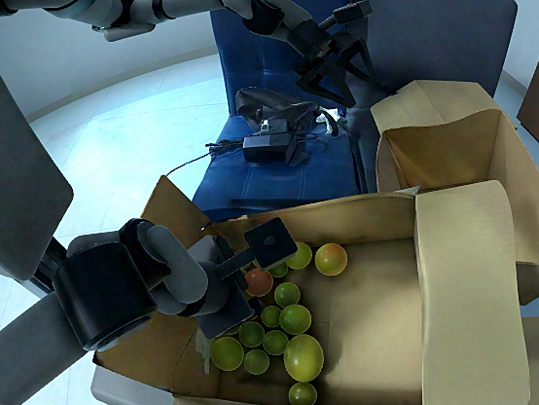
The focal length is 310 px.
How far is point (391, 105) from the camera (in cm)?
82.8
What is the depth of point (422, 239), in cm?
32.5
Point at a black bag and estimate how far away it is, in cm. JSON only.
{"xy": [274, 106], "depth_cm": 88.7}
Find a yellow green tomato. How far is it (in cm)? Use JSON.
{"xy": [296, 357], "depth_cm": 37.8}
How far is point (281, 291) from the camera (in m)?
0.448
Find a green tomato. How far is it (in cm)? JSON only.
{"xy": [292, 318], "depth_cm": 41.8}
